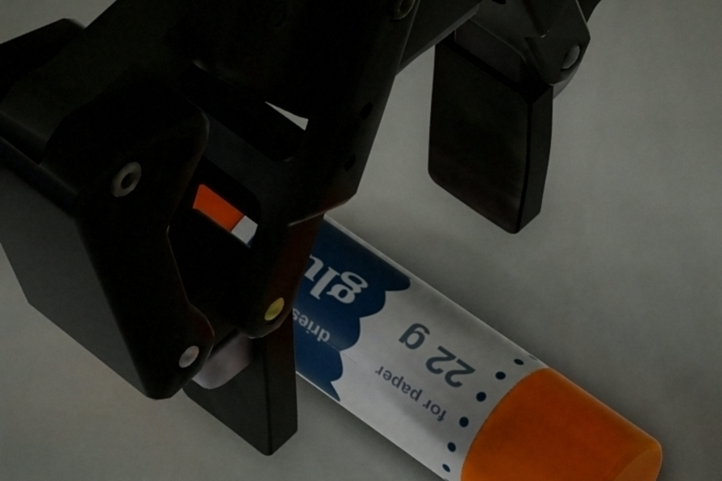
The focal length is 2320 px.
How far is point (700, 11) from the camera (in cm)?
49.5
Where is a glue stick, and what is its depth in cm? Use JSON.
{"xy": [392, 362], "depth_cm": 41.1}
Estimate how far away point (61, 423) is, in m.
0.434
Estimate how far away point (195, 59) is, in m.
0.308
